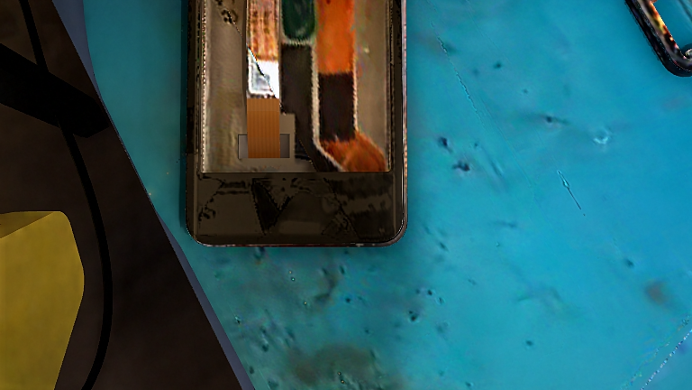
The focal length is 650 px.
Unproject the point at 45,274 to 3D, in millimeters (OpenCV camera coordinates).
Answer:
(-39, 10, 84)

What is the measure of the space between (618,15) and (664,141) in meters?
0.046

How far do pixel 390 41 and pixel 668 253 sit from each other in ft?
0.380

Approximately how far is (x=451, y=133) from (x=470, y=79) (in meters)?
0.019

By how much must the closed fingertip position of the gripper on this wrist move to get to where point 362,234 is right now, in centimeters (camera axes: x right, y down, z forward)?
(-0.3, 0.6, 11.5)

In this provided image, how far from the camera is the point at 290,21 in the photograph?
21.5cm

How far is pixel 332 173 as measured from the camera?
0.207 m

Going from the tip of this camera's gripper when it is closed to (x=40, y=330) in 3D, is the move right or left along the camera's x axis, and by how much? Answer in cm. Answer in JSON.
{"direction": "left", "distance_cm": 4.8}

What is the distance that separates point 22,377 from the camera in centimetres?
7.9

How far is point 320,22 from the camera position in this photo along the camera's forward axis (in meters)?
0.215

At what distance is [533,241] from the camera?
215 mm

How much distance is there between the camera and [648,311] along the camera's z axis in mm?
214

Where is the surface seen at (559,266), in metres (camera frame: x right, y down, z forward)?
(0.071, 0.024, 0.215)

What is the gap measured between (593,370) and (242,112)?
0.143m

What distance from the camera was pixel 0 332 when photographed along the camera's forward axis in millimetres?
74

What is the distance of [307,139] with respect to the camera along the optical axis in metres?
0.212

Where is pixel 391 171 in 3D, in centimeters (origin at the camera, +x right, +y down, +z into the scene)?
(1.5, -0.7, 20.8)

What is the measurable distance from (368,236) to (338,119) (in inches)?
1.56

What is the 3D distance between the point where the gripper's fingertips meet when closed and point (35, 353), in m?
0.050

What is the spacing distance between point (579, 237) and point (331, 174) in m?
0.086

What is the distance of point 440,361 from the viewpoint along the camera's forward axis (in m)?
0.212

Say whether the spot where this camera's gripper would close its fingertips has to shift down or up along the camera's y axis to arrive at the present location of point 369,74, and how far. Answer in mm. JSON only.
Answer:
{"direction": "up", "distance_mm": 47}
